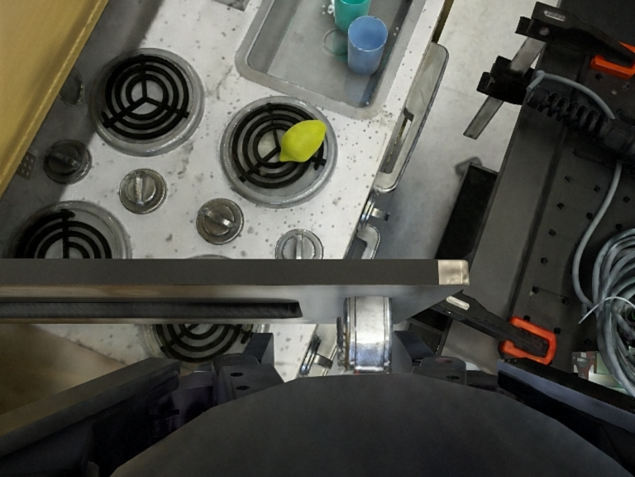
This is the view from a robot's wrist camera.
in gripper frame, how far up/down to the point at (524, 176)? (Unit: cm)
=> Shift 8.5 cm up.
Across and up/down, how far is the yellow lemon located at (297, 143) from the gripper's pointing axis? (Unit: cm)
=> You'd move 2.7 cm left and 12.7 cm up.
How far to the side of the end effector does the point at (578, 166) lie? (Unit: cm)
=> 21.6 cm right or so.
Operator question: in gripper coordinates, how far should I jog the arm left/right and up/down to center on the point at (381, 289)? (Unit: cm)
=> It's 1.7 cm right and 2.6 cm up.
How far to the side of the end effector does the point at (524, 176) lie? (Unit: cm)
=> 17.4 cm right or so.
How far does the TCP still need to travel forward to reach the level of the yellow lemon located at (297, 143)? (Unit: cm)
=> Estimated 39.6 cm.
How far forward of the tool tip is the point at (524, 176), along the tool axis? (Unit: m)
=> 0.291 m more.
